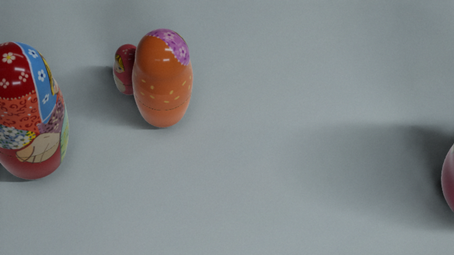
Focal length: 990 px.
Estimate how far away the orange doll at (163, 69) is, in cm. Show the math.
Real span ≈ 4.0 cm
Opposite edges: (133, 69), (192, 69)
Apparent span = 192 - 133 = 59 px
Distance from the camera = focal length · real span / apparent span = 990 · 4.0 / 59 = 67.1 cm
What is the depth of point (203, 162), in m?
0.703
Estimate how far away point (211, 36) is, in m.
0.753
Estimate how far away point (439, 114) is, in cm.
73.2
